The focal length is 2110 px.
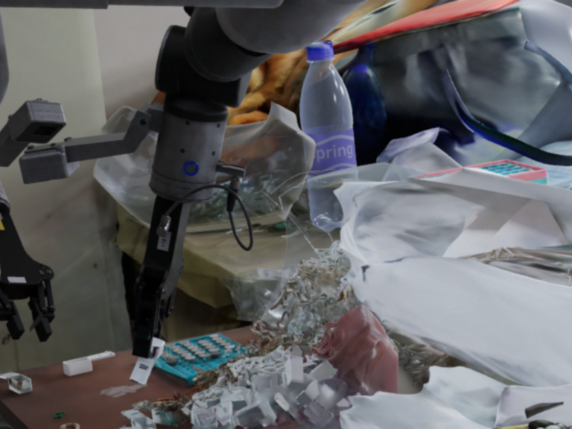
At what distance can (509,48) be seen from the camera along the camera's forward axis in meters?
2.54

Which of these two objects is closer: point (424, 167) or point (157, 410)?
point (157, 410)

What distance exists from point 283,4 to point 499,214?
2.149 feet

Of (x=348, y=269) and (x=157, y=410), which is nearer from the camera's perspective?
(x=157, y=410)

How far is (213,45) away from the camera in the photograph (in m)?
1.70

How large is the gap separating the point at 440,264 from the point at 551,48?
29.72 inches

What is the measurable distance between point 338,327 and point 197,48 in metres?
0.33

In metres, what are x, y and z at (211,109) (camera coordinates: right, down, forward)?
(-0.064, -0.091, 1.828)

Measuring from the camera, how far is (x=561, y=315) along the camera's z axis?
183.1 cm

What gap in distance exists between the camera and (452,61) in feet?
8.27

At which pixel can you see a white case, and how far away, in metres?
(138,378), 1.893 metres

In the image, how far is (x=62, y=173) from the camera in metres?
1.86

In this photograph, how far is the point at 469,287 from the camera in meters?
1.89

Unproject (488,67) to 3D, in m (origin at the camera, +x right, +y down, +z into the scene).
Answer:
(0.243, -0.177, 2.536)

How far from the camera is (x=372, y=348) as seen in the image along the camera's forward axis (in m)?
1.86

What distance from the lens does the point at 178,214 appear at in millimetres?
1857

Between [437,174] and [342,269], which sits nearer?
[342,269]

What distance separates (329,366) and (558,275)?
0.24 meters
